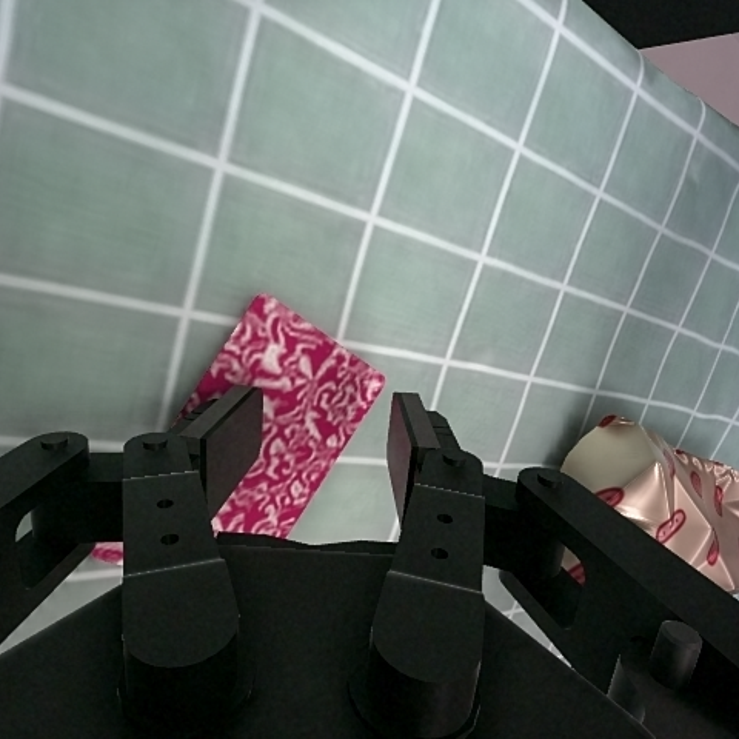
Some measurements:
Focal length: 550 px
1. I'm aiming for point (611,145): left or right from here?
right
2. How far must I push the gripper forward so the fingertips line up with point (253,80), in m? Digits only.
0.009
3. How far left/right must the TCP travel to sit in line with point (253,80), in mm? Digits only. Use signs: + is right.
-16
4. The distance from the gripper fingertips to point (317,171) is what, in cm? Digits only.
7.0
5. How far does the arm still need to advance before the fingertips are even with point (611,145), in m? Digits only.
0.080
